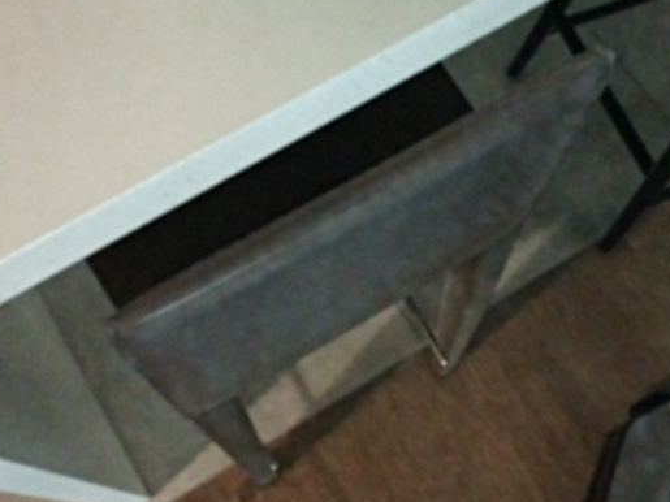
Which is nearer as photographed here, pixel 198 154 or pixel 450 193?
pixel 198 154

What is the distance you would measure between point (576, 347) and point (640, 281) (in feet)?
0.540

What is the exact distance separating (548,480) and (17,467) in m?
0.821

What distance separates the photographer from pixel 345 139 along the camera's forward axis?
0.723 m

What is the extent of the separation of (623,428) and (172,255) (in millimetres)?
624

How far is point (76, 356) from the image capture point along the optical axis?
123.1cm

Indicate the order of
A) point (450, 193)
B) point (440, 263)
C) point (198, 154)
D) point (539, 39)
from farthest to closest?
point (539, 39), point (440, 263), point (450, 193), point (198, 154)

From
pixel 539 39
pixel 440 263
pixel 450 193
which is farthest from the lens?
pixel 539 39

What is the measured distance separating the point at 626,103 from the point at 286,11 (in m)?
1.129

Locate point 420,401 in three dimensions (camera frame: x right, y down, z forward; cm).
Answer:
(13.9, 24.6, 121.0)

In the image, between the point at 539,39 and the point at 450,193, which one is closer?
the point at 450,193

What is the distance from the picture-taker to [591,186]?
135.6 centimetres

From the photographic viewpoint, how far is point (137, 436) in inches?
46.52

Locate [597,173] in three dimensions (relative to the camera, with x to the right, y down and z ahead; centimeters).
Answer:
(46.1, -13.1, 136.6)

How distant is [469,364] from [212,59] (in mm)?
902

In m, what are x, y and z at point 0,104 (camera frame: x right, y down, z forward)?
(-0.183, -0.079, 0.419)

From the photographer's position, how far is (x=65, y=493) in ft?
2.723

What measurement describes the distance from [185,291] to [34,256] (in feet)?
0.289

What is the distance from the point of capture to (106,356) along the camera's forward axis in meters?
1.231

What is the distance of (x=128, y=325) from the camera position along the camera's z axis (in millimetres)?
441

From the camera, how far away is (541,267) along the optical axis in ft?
4.258

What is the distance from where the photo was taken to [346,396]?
3.975 feet
